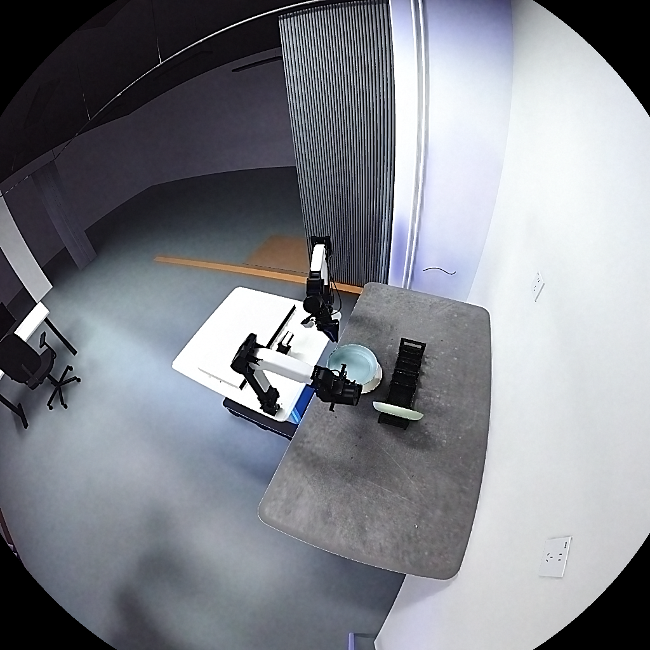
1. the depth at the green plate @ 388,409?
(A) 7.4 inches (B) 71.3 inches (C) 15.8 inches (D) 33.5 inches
(D)
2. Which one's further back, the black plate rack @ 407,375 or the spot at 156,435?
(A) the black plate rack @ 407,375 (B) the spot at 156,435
(B)
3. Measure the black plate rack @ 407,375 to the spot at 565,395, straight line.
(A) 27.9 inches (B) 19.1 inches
(A)
